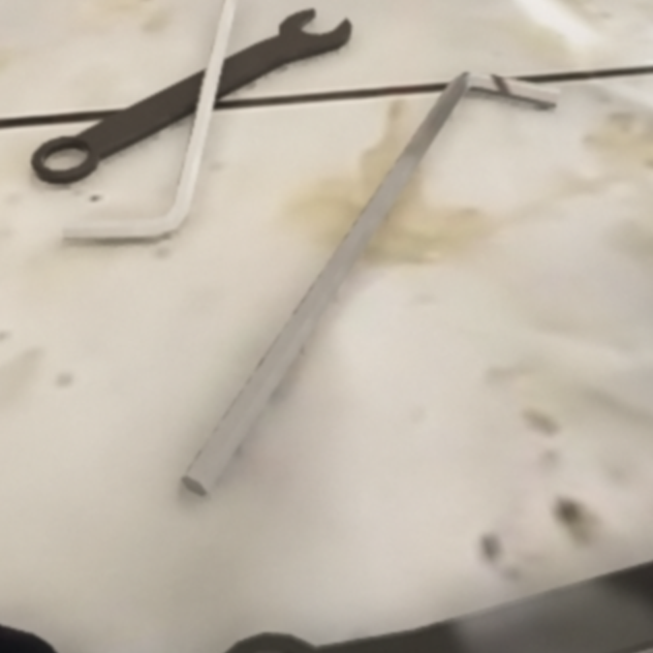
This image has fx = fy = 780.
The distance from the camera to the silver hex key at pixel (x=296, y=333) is 0.181 meters.
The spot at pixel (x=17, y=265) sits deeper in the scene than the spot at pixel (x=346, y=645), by 0.058 meters.
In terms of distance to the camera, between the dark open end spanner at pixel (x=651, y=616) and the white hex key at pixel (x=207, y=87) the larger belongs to the white hex key.
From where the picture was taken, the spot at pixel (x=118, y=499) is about 0.161 meters away.
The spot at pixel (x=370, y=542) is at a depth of 0.158 meters.
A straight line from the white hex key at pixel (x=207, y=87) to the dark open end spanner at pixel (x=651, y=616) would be 0.179 meters long.
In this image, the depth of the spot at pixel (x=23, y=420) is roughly 0.171 meters.
